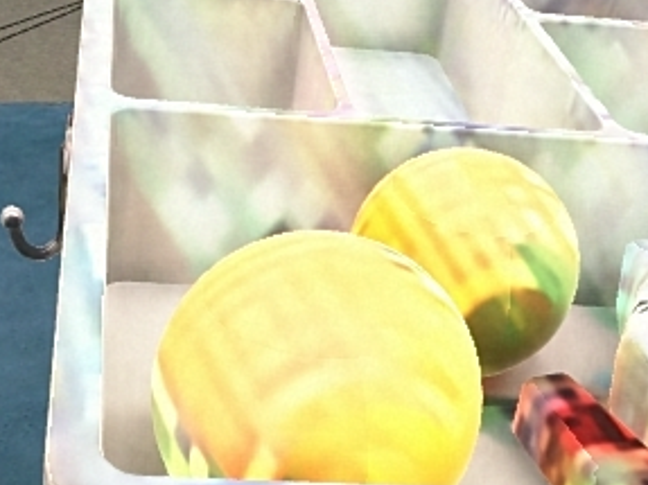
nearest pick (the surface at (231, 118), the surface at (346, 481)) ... surface at (346, 481)
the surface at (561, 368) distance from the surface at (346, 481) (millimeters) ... 73
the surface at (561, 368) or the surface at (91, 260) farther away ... surface at (561, 368)
